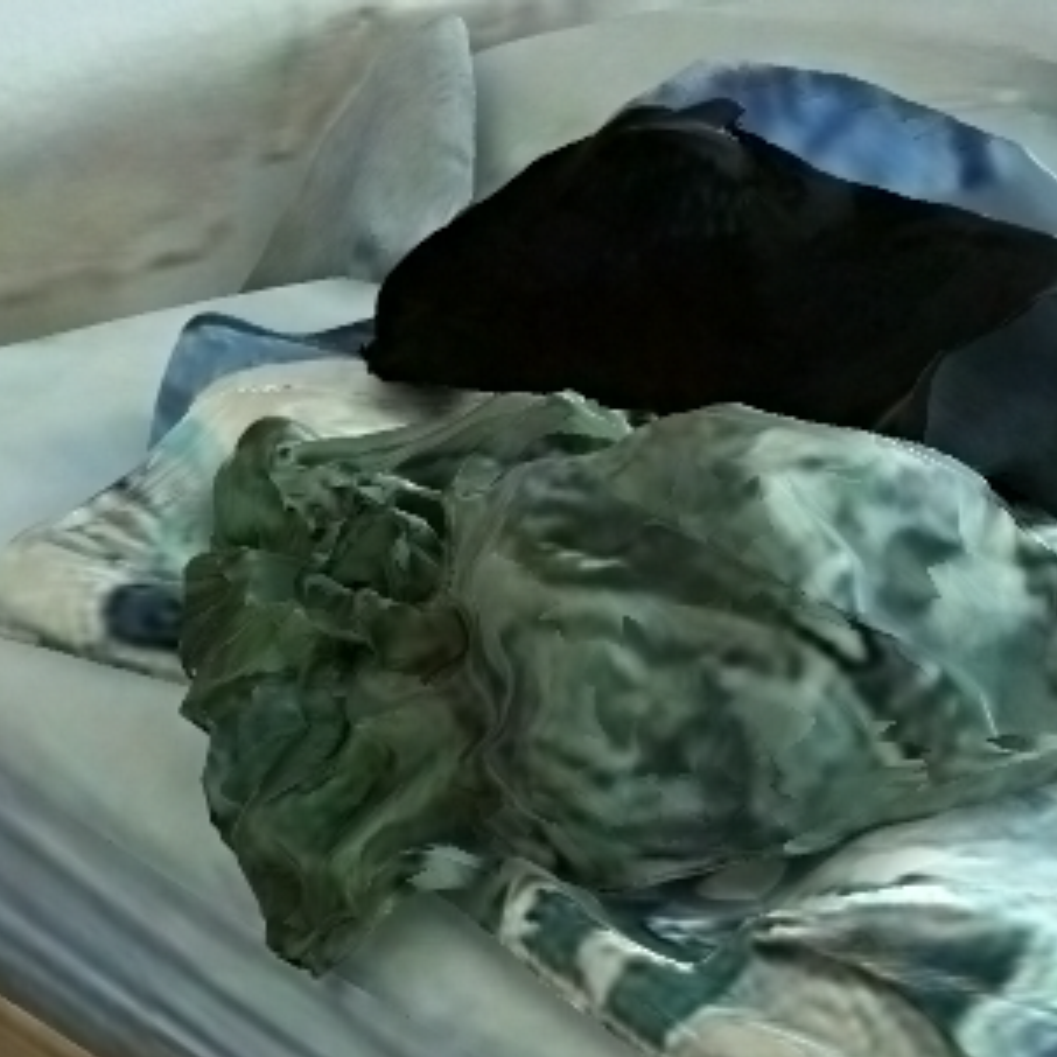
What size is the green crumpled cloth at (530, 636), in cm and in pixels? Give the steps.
Real span ~ 34.6 cm
Edges: (192, 722), (1014, 514)
Span in pixels = sqrt((1014 - 192)**2 + (722 - 514)**2) = 848 px
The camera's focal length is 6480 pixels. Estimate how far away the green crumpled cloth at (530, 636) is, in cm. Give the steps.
Distance = focal length * real span / span in pixels = 6480 * 34.6 / 848 = 264.4 cm
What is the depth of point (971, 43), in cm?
337.2
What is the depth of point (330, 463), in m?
2.658
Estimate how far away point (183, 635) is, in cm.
273.5
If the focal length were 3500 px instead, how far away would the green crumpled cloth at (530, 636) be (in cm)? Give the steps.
Distance = focal length * real span / span in pixels = 3500 * 34.6 / 848 = 142.8 cm
